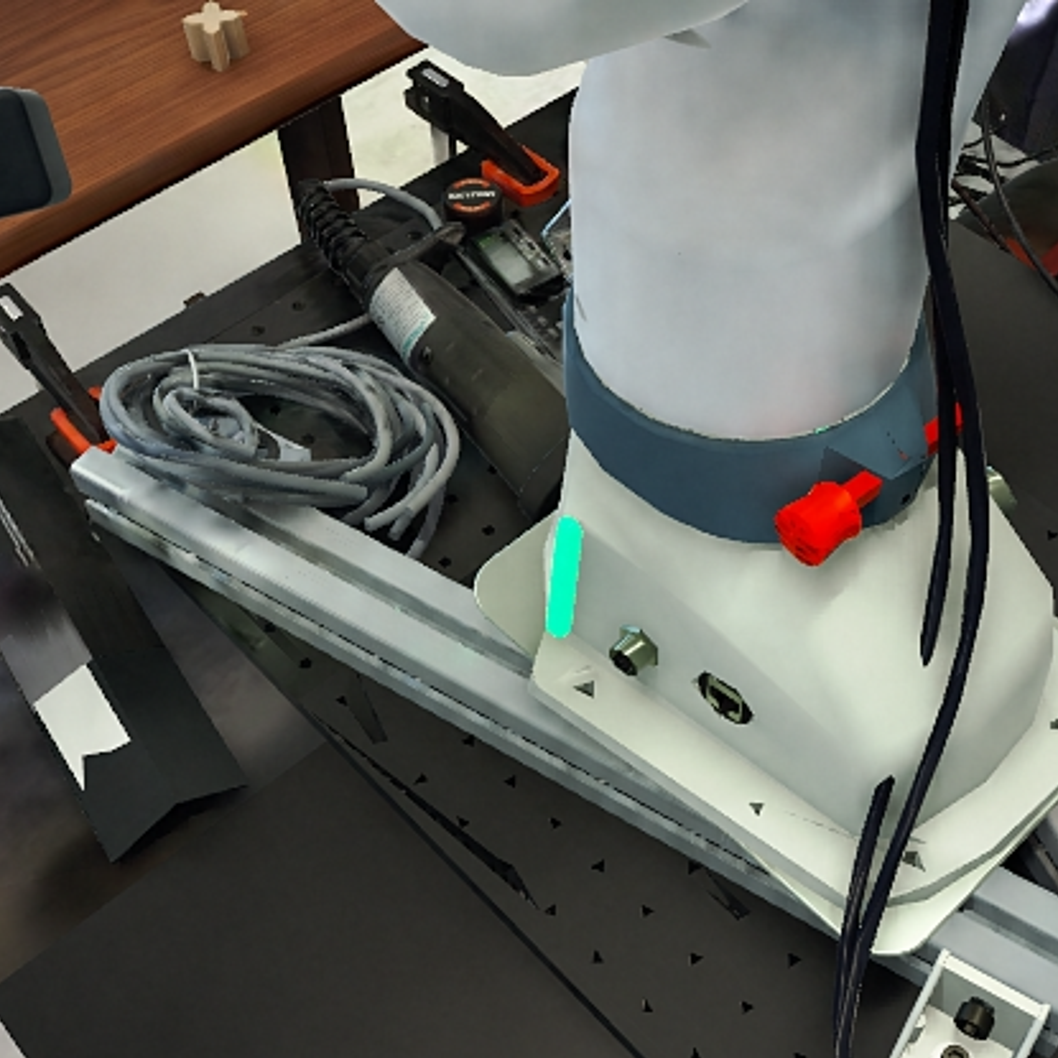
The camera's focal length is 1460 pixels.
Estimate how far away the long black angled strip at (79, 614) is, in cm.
60.0
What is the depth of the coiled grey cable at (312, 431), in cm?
62.3
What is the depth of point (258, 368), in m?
0.668
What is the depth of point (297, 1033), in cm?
53.2
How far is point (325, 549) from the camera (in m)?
0.602
